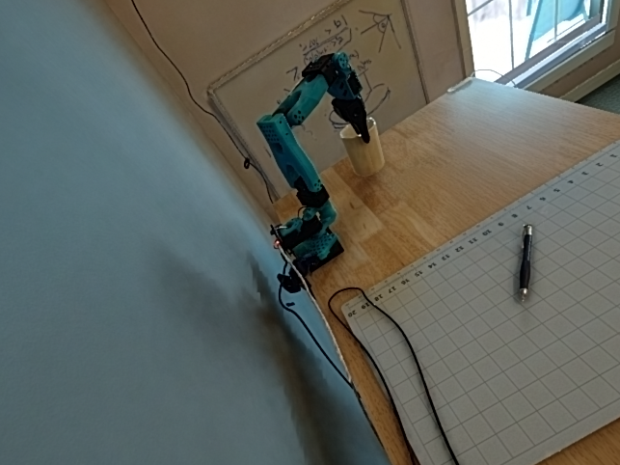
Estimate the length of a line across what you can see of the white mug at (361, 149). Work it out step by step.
True span ~ 7.3 cm
Opposite edges: (347, 154), (379, 143)
Span in the image = sqrt((379 - 347)**2 + (154 - 143)**2) = 34 px
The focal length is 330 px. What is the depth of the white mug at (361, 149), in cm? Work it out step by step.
Distance = focal length * true span / span in the image = 330 * 7.3 / 34 = 70.9 cm
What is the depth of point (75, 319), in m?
0.25
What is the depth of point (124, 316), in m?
0.30
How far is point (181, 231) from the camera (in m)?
0.53
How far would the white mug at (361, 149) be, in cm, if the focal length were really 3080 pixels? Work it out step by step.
Distance = focal length * true span / span in the image = 3080 * 7.3 / 34 = 661.3 cm
